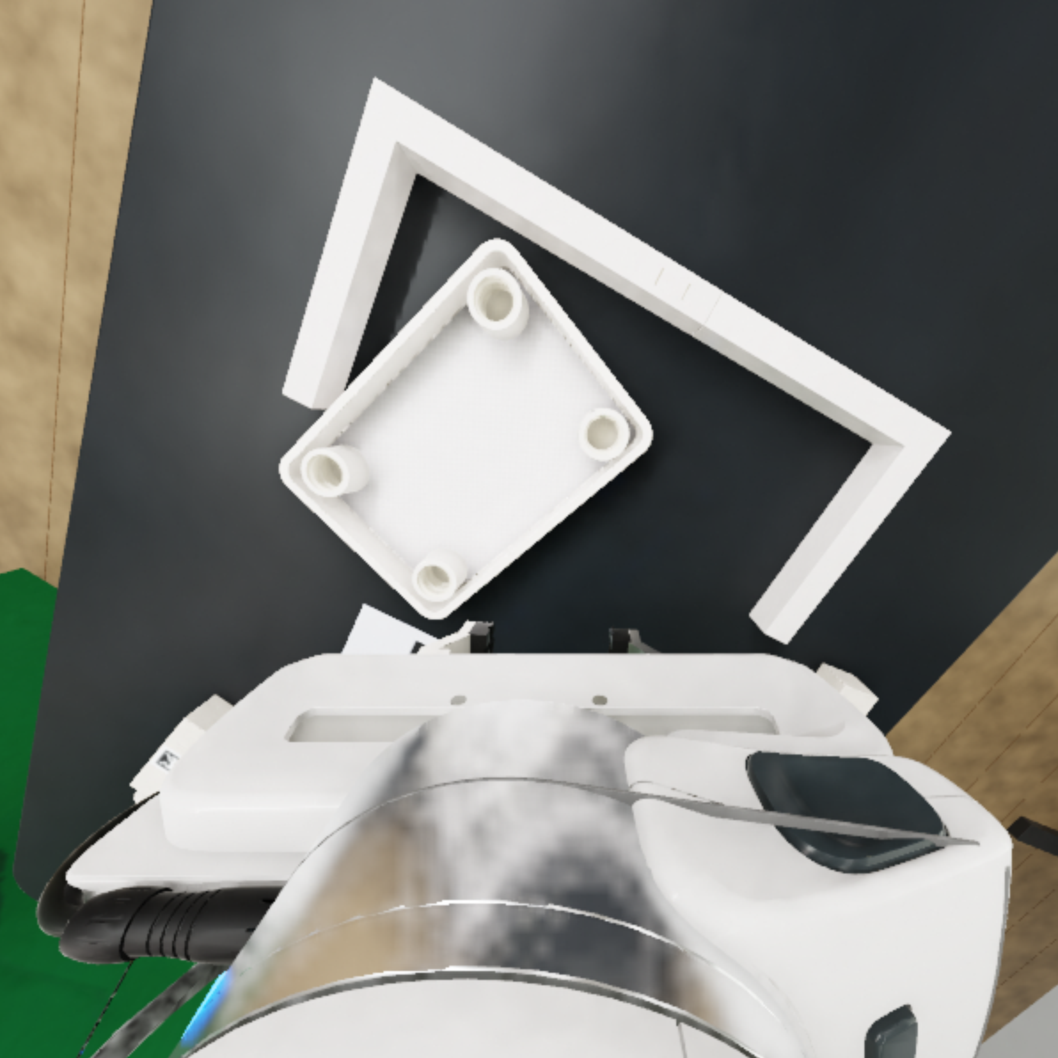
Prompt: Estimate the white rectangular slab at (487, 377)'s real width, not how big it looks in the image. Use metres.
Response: Approx. 0.210 m

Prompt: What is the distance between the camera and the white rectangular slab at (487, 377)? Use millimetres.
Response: Approx. 267 mm

